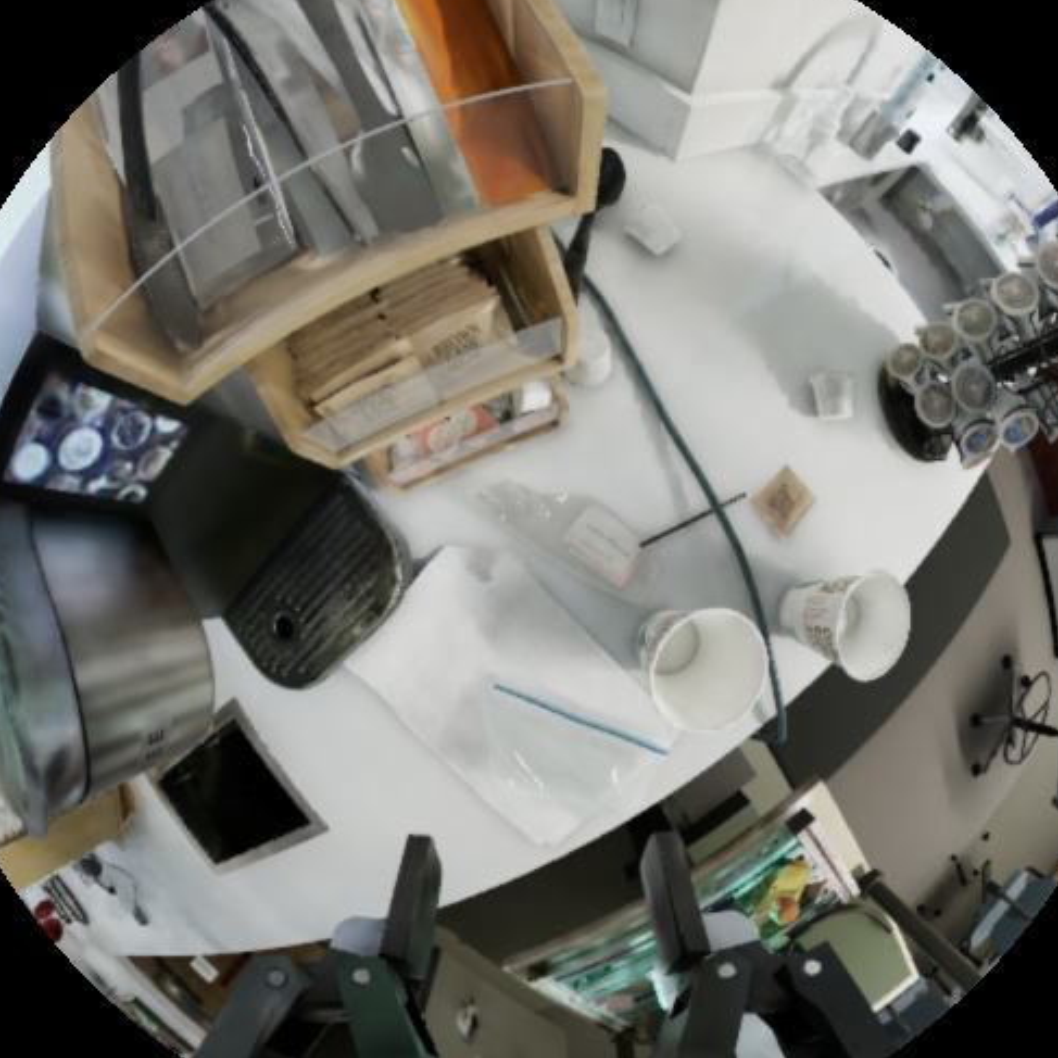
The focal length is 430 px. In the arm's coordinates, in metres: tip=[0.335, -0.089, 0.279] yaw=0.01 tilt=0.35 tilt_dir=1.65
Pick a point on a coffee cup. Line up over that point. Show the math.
Coffee cup: at (813, 611)
Going straight down, the gripper lands at: (544, 645)
Gap right in the image ≈ 0.224 m
Gap up in the image ≈ 0.033 m
Image right, in the arm's axes = (cos(yaw), sin(yaw)) = (cos(0.01), sin(0.01)) = (1.000, 0.010)
Image up, in the arm's axes = (-sin(yaw), cos(yaw)) = (-0.010, 1.000)
Move = gap right × image right + gap up × image up = 0.224 × (1.000, 0.010) + 0.033 × (-0.010, 1.000) = (0.224, 0.035) m
Goal = tip + move = (0.335, -0.089) + (0.224, 0.035) = (0.559, -0.054) m
Length of the move = √(0.224² + 0.035²) = 0.227 m
Lined up to begin with (within 0.02 m)? 0.227 ≥ 0.02, so no
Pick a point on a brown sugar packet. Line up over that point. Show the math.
Brown sugar packet: at (778, 511)
Going straight down, the gripper lands at: (544, 645)
Gap right in the image ≈ 0.226 m
Gap up in the image ≈ 0.122 m
Image right, in the arm's axes = (cos(yaw), sin(yaw)) = (cos(0.01), sin(0.01)) = (1.000, 0.010)
Image up, in the arm's axes = (-sin(yaw), cos(yaw)) = (-0.010, 1.000)
Move = gap right × image right + gap up × image up = 0.226 × (1.000, 0.010) + 0.122 × (-0.010, 1.000) = (0.225, 0.124) m
Goal = tip + move = (0.335, -0.089) + (0.225, 0.124) = (0.560, 0.035) m
Length of the move = √(0.225² + 0.124²) = 0.257 m
Lined up to begin with (within 0.02 m)? 0.257 ≥ 0.02, so no
